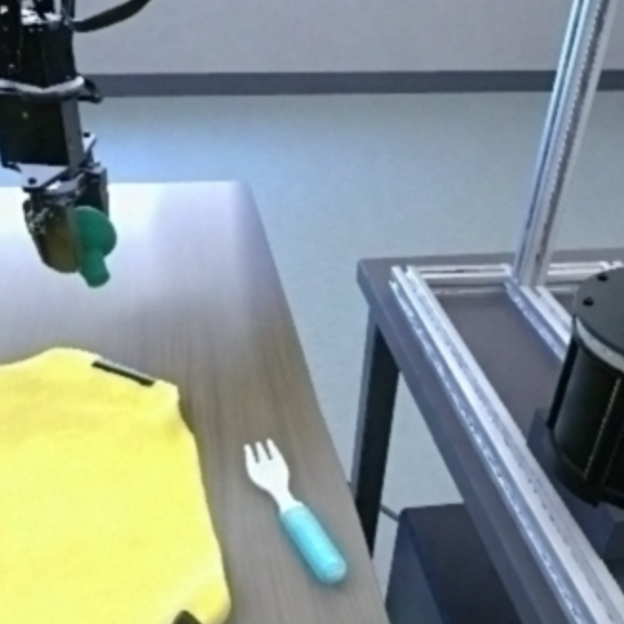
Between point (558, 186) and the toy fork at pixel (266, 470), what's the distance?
Straight line: 302 mm.

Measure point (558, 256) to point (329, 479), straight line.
366 mm or so.

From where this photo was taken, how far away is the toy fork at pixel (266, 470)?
About 415 mm.

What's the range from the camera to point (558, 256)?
The depth is 690 mm.

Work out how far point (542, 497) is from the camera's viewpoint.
It's roughly 391 mm from the lens.

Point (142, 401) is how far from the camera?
About 459 mm.

